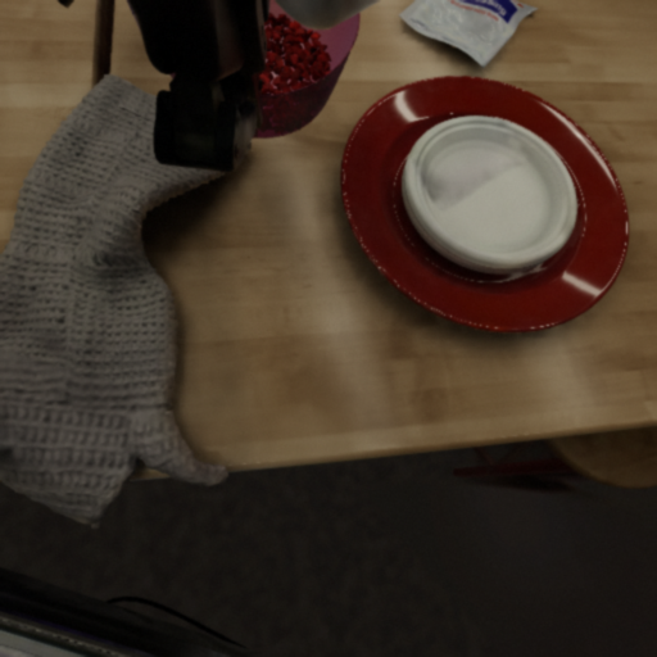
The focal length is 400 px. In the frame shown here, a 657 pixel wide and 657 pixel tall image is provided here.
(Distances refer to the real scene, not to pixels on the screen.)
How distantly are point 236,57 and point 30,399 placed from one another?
252 millimetres

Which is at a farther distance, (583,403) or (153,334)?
(583,403)

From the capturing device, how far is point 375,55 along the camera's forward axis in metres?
0.415

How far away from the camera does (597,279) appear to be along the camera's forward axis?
1.102 ft

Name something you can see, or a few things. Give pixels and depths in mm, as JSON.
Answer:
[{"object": "white plate", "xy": [479, 213], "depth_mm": 350}]

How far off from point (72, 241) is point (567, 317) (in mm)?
391

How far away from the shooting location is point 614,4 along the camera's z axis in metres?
0.483

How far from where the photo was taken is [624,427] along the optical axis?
327 millimetres

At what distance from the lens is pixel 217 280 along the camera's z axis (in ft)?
1.061

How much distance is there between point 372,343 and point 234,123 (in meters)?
0.216

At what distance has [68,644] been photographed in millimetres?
319

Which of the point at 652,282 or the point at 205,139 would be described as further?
the point at 652,282

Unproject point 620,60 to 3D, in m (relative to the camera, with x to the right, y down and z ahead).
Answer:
(0.332, -0.304, 0.455)

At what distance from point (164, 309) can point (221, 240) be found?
0.078 m

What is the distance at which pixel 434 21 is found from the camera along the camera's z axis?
0.436 meters

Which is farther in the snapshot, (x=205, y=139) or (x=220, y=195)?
(x=220, y=195)

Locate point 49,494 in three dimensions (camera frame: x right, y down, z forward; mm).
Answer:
(-183, 109, 263)

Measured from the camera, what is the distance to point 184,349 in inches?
11.97
